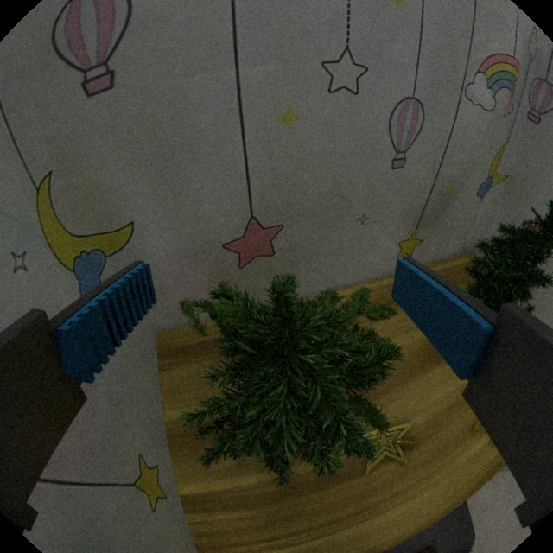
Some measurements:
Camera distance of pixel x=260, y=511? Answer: approx. 30.3cm
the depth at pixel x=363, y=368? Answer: approx. 24.1cm
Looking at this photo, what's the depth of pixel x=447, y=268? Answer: approx. 66.5cm
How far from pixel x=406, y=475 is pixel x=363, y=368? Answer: approx. 34.2cm
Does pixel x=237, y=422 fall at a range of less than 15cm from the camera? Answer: no
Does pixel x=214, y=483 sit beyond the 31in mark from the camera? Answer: no
